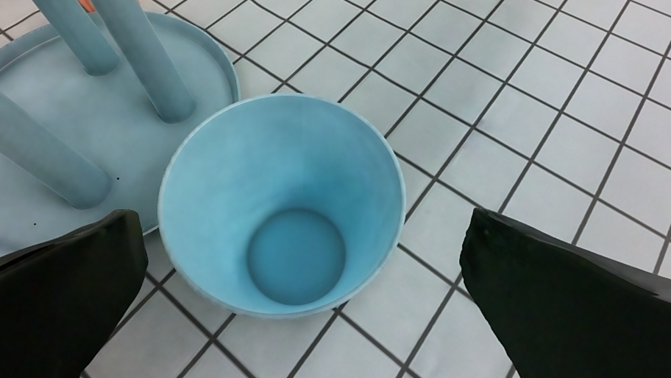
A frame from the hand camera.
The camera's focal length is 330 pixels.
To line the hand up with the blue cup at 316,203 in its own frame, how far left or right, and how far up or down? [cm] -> The gripper should go 0.2 cm to the right and 2.1 cm down.
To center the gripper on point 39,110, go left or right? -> Confirmed: left.
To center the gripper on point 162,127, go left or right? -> Confirmed: left.
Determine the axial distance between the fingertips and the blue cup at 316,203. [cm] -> It's 6.7 cm.
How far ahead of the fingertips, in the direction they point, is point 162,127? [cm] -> 11.5 cm more.
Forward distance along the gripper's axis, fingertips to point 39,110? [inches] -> Approx. 4.9 in.
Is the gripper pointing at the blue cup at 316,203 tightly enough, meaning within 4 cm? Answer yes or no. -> Yes
